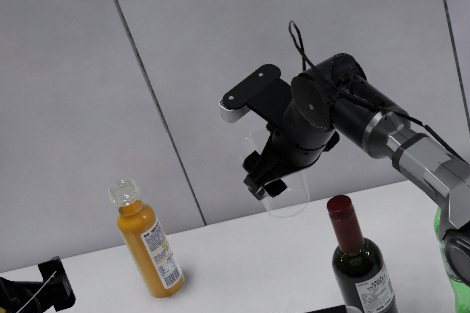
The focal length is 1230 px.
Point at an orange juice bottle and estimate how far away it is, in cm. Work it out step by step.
Location: (147, 245)
Edge pixels: (127, 246), (162, 229)
Span in pixels = sqrt((162 - 127)^2 + (246 - 229)^2) = 39 px
True span ≈ 5.3 cm
Depth = focal length * true span / span in pixels = 1230 * 5.3 / 39 = 167.2 cm
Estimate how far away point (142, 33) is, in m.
1.59
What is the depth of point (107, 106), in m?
1.66
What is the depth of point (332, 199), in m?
1.40
